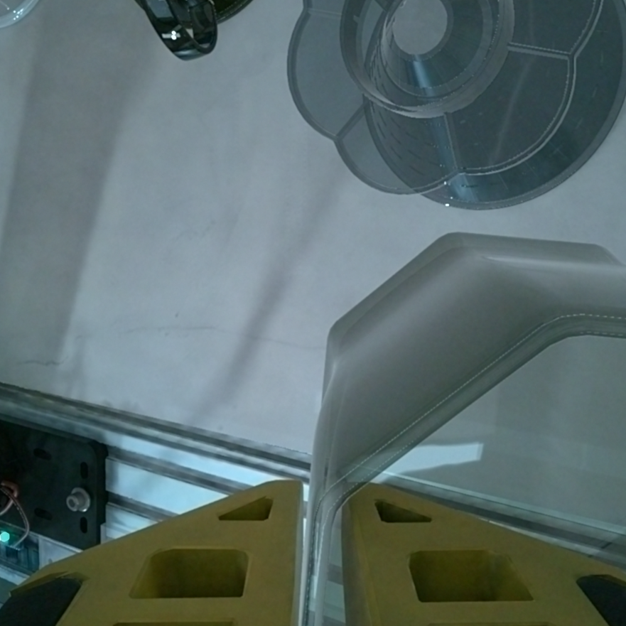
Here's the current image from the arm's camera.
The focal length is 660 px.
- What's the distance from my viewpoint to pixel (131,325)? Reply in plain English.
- Depth: 377 millimeters.
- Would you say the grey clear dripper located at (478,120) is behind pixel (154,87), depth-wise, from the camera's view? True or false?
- False
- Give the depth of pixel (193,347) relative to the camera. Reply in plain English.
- Around 358 millimeters.
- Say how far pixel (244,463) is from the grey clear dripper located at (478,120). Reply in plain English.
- Somewhere around 225 millimeters.
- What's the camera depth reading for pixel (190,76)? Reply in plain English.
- Pixel (190,76) sits about 336 millimeters away.
